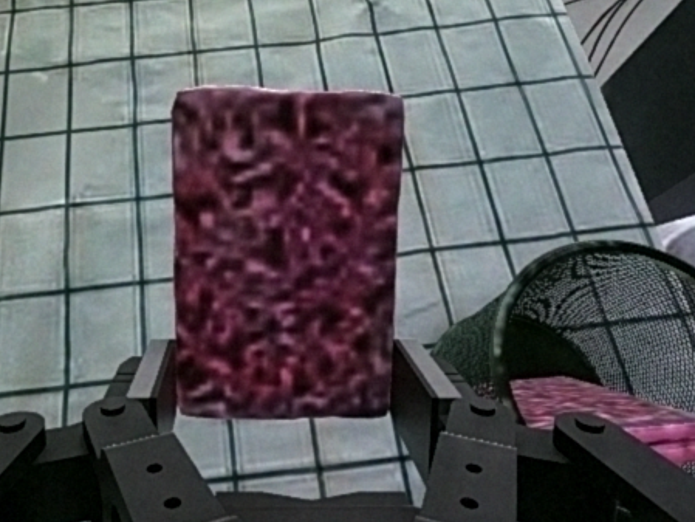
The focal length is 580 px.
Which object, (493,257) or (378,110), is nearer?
(378,110)

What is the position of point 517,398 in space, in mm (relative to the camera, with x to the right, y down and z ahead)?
(63, 52, 257)

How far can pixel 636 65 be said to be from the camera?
24.19 inches

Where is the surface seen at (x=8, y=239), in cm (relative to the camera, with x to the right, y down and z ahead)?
(-18.3, -1.2, 28.2)

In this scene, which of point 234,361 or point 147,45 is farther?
point 147,45

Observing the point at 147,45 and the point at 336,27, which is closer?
the point at 147,45

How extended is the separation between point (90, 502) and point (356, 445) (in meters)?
0.184

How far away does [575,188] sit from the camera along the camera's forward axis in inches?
13.46

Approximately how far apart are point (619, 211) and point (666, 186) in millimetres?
303

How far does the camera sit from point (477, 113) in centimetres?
34.8

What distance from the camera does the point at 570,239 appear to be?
1.089ft

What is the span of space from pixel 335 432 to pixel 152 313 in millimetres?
105

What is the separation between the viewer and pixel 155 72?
1.069 feet

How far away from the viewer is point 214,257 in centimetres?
15.0

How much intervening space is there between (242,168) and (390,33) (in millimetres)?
250

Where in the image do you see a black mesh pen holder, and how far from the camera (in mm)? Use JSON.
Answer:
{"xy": [530, 339], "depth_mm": 308}

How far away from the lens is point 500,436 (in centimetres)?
11.9

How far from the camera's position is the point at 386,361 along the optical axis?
167 millimetres
